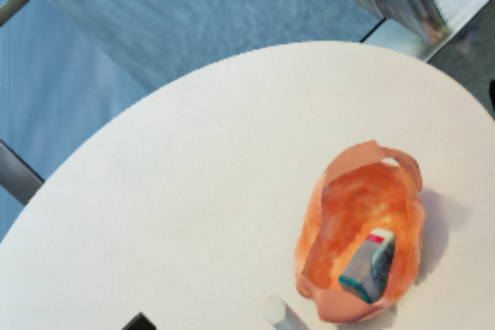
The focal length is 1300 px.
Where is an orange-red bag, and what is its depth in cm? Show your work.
Position in the image: (323, 245)
Edge pixels: (349, 322), (371, 140)
Apparent span = √((371 − 349)² + (322 − 140)²) = 183 px
True span ≈ 24.6 cm
Depth = focal length × true span ÷ apparent span = 1300 × 24.6 ÷ 183 = 174.8 cm
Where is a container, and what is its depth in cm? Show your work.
Position in the image: (377, 249)
Edge pixels: (355, 252), (388, 274)
Apparent span = √((388 − 355)² + (274 − 252)²) = 40 px
True span ≈ 5.3 cm
Depth = focal length × true span ÷ apparent span = 1300 × 5.3 ÷ 40 = 172.2 cm
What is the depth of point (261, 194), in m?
1.92
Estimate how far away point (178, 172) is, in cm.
200.8
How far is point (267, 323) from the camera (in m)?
1.78
